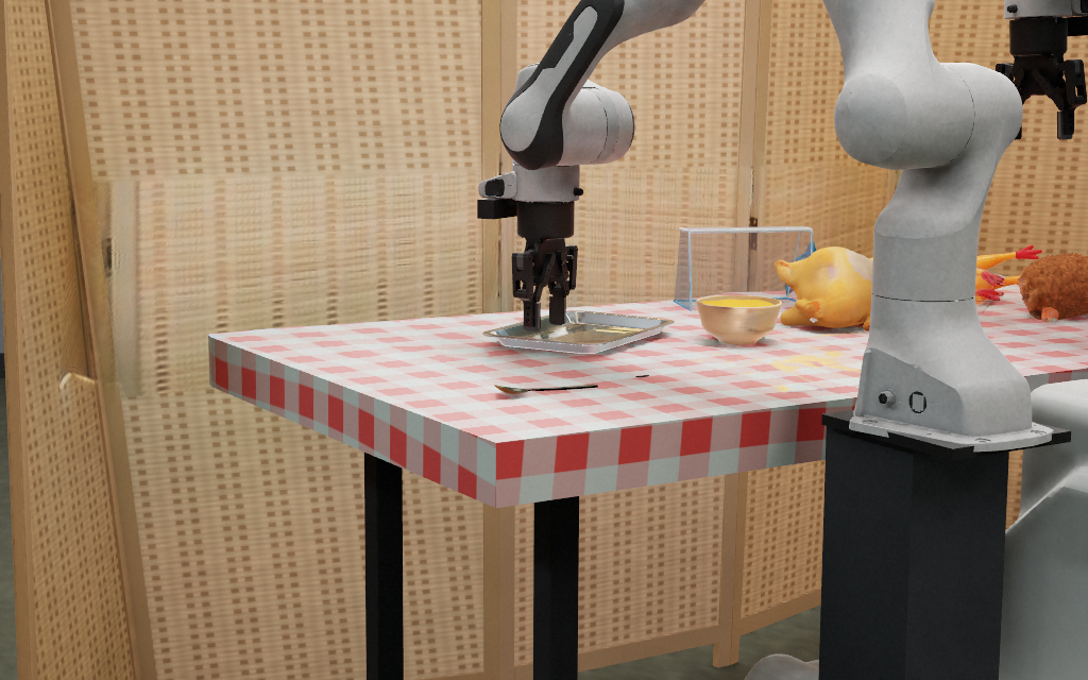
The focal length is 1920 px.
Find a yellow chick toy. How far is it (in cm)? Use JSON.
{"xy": [822, 289], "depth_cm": 272.4}
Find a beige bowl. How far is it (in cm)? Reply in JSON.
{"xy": [753, 318], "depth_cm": 258.4}
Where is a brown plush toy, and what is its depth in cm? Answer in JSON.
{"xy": [1053, 278], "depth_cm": 284.0}
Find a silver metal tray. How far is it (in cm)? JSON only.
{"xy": [615, 326], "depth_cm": 275.5}
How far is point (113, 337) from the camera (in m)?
2.893
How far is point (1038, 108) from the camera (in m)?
3.516
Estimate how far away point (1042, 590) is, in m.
2.158
